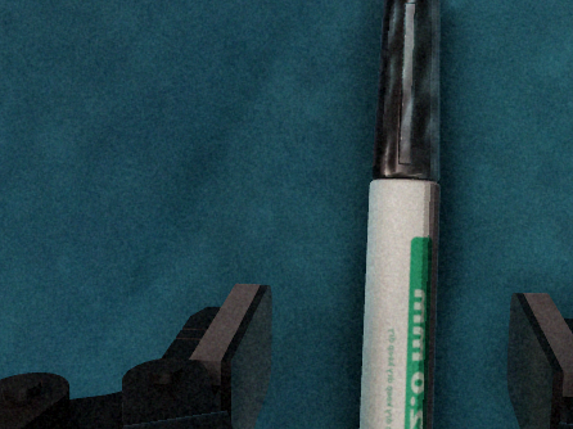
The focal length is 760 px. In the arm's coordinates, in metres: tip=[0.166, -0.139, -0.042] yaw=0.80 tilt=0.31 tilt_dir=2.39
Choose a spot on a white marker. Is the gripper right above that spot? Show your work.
White marker: pixel (392, 279)
Spot straight below the gripper: (389, 335)
Gap right in the image ≈ 0.000 m
Gap up in the image ≈ 0.011 m
Image right, in the arm's axes = (cos(yaw), sin(yaw)) = (cos(0.80), sin(0.80)) = (0.697, 0.717)
Image up, in the arm's axes = (-sin(yaw), cos(yaw)) = (-0.717, 0.697)
Move = gap right * image right + gap up * image up = 0.000 * (0.697, 0.717) + 0.011 * (-0.717, 0.697) = (-0.008, 0.008) m
Goal = tip + move = (0.166, -0.139) + (-0.008, 0.008) = (0.158, -0.131) m
Distance to move = sqrt((-0.008)^2 + 0.008^2) = 0.011 m
Lined up (within 0.02 m)? 0.011 < 0.02, so yes
